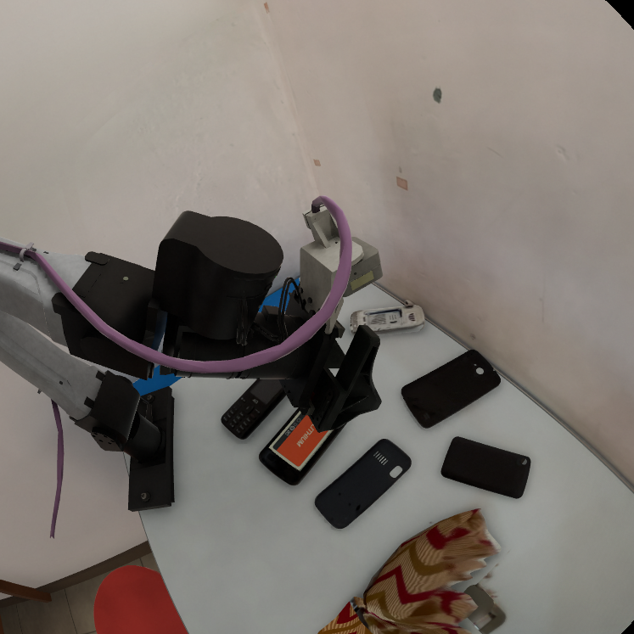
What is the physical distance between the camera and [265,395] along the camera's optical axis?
1.401ft

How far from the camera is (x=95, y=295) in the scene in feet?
0.582

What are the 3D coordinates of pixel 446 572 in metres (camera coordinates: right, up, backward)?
(0.129, -0.240, -0.204)

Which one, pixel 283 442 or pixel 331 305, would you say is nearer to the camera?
pixel 331 305

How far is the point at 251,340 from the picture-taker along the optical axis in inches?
8.87

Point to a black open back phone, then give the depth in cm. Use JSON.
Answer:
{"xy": [277, 461], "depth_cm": 35.6}

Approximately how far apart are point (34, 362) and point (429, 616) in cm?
47.1

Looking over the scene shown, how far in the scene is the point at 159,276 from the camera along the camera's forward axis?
0.166m

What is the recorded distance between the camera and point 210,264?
0.153 meters

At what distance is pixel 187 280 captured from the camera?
16.9 centimetres

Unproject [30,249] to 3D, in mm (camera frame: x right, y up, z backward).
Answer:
(-221, 55, -162)

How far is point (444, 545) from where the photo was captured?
222 millimetres

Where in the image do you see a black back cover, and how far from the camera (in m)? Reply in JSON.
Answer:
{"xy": [427, 403], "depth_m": 0.373}

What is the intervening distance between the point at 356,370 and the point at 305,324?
0.095m

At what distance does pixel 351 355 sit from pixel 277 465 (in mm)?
205

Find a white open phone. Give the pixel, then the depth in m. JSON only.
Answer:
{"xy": [414, 317], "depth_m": 0.468}

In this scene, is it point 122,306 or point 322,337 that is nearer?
point 122,306

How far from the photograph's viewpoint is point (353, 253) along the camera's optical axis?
22.0 centimetres

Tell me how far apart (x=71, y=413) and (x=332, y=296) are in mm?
344

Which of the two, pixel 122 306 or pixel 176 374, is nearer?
pixel 122 306

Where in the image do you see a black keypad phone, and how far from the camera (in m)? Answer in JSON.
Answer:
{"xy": [257, 396], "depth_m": 0.428}

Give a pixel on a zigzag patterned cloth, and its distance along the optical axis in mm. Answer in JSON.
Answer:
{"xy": [426, 603], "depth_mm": 182}
